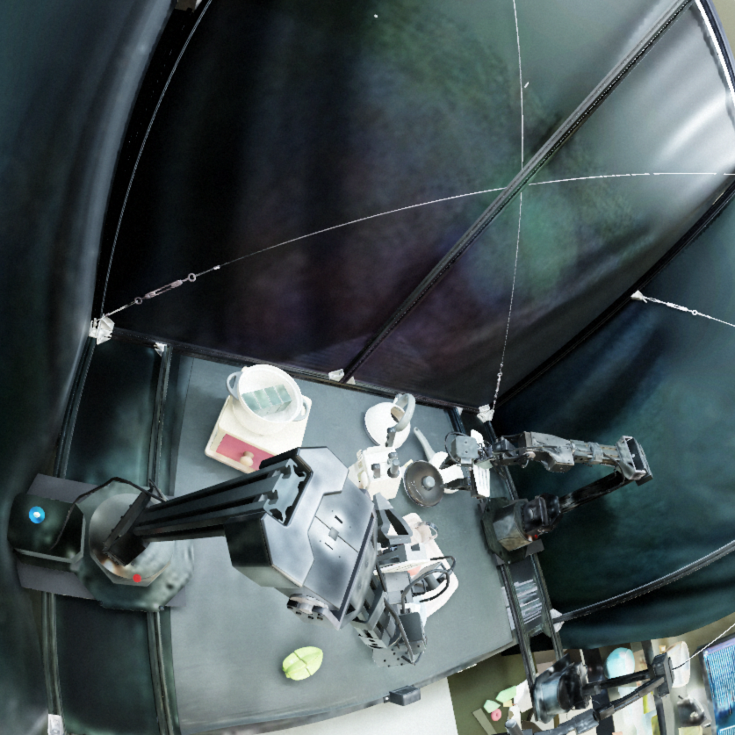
From the viewpoint of this photo, the white pot at x=268, y=422 is 57.2 centimeters away.
The distance from the camera to point x=431, y=386 exceeds that to the dark pot lid at x=419, y=483 by 24.7 centimeters.
Between point x=416, y=656 and point x=575, y=472, the nearer to the camera turns out to be point x=416, y=656.
Looking through the camera, point x=226, y=311 is about 70.9 centimeters away.
